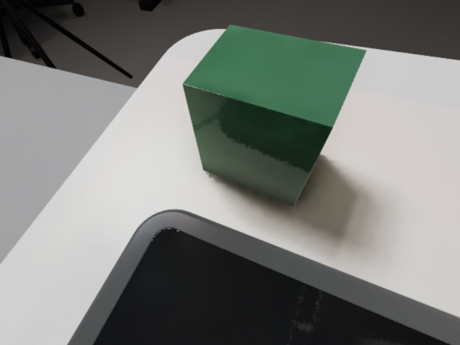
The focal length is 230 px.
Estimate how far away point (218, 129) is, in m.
0.07
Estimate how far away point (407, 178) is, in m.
0.08
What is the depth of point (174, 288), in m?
0.07
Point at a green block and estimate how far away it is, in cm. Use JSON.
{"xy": [265, 97], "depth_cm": 5.3}
